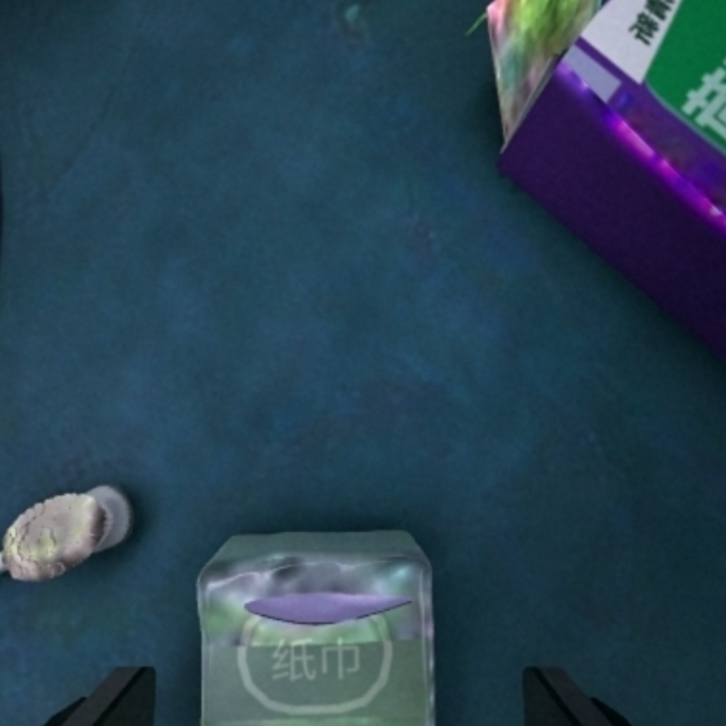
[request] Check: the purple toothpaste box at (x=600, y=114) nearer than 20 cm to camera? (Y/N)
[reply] Y
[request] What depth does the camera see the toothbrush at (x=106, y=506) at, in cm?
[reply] 10.6 cm
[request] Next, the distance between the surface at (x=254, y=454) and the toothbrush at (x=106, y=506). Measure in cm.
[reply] 4.1 cm
